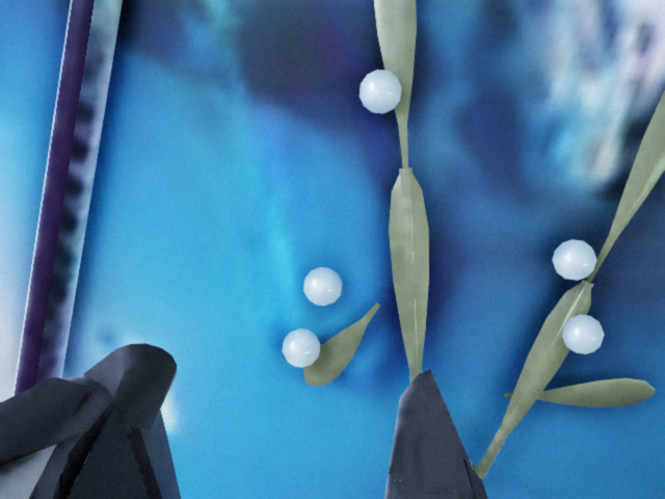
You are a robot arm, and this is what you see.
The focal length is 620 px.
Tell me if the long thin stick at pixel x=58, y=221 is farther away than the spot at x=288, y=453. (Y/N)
N
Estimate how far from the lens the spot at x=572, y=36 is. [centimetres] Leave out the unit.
15
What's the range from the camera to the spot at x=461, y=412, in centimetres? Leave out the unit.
17
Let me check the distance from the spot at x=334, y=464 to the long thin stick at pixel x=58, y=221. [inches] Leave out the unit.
4
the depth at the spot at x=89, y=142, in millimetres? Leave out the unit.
146
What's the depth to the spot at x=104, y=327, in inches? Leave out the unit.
7
